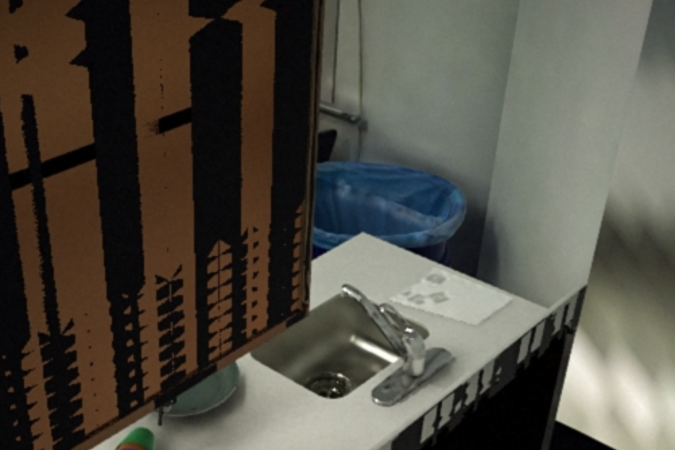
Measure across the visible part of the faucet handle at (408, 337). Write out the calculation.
Physical span ≈ 12.9 cm
Edge pixels: (392, 306), (420, 359)
Span in pixels = √((420 − 392)² + (359 − 306)²) = 60 px
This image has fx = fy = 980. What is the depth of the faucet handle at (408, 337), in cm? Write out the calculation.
Depth = focal length × physical span ÷ span in pixels = 980 × 12.9 ÷ 60 = 210.7 cm
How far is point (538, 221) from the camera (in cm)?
259.6
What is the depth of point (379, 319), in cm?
212.4
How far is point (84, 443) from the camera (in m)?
1.190
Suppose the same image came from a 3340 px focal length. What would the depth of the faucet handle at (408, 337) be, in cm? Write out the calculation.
Depth = focal length × physical span ÷ span in pixels = 3340 × 12.9 ÷ 60 = 718.1 cm
